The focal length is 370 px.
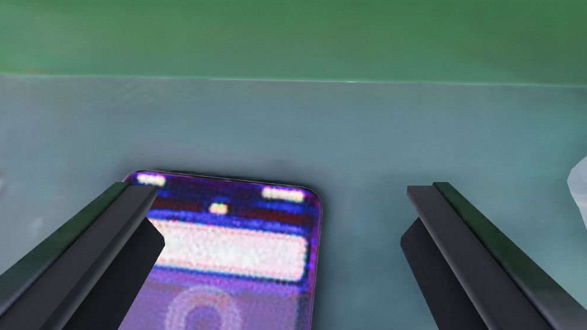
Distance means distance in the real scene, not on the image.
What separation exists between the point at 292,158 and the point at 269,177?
0.012 metres

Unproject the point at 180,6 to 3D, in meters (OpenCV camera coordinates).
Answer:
(-0.049, -0.068, 0.162)

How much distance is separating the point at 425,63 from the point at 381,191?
58mm

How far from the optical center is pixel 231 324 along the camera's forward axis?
13.7 cm

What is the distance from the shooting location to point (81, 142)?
0.155 metres

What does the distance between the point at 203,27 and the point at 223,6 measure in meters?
0.012

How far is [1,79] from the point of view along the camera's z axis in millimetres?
158

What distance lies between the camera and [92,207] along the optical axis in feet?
0.303

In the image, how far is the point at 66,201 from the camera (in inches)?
6.02

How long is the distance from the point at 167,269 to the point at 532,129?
157 millimetres

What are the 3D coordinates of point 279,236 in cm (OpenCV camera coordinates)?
(-0.5, 2.7, 14.1)

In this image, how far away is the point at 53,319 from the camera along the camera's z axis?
0.061m

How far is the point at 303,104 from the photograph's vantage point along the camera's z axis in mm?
157

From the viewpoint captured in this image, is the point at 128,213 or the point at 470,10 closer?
the point at 128,213

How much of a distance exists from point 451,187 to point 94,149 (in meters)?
0.137

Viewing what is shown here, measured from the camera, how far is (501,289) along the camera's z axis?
0.066 meters

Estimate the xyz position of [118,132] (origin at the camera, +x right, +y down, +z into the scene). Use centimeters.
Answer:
(-7.3, -1.3, 15.6)

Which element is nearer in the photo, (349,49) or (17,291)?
(17,291)

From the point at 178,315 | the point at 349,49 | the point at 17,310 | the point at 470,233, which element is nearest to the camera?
the point at 17,310

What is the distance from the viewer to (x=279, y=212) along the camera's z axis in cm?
14.1

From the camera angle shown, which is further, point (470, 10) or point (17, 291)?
point (470, 10)

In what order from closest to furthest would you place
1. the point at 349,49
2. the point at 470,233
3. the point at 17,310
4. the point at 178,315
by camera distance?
the point at 17,310
the point at 470,233
the point at 178,315
the point at 349,49

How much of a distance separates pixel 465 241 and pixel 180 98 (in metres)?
0.123
